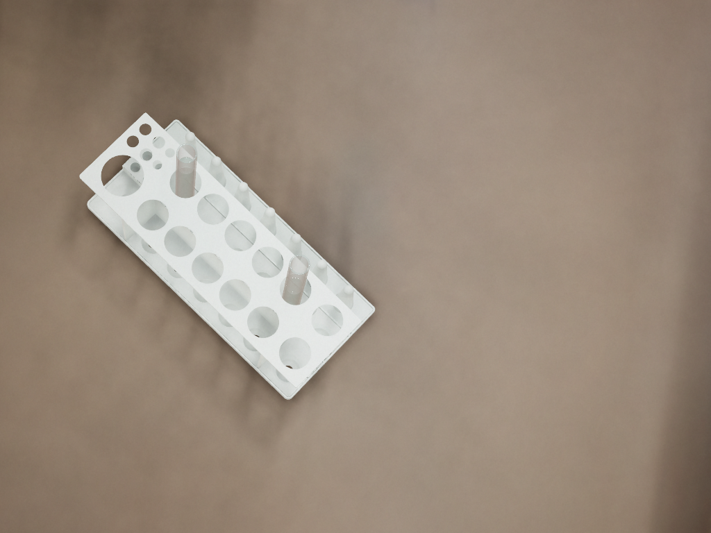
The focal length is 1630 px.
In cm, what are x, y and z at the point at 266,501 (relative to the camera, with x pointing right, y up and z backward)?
(-6.9, -18.3, -126.2)

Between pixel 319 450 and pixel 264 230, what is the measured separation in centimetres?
18.9

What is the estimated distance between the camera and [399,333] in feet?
4.258

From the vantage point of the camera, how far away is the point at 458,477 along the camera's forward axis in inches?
50.43

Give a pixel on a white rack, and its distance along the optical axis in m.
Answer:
(213,257), 1.242 m

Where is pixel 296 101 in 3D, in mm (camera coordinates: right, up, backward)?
(-48, 134, -1325)

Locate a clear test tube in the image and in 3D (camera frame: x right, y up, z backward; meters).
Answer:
[184, 153], at (-0.123, 0.081, -1.172)

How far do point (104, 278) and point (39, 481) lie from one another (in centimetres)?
16.6

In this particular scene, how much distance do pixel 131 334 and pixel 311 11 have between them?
306mm

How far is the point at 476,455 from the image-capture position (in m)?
1.286

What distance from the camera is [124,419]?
126.3 cm

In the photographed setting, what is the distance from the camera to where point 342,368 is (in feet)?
4.225

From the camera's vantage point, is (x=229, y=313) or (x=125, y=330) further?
(x=125, y=330)

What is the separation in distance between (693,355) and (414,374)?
0.228 metres

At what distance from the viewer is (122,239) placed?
1282 mm

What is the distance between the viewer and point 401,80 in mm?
1338

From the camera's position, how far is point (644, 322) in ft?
4.330

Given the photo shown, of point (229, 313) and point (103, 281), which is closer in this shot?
point (229, 313)
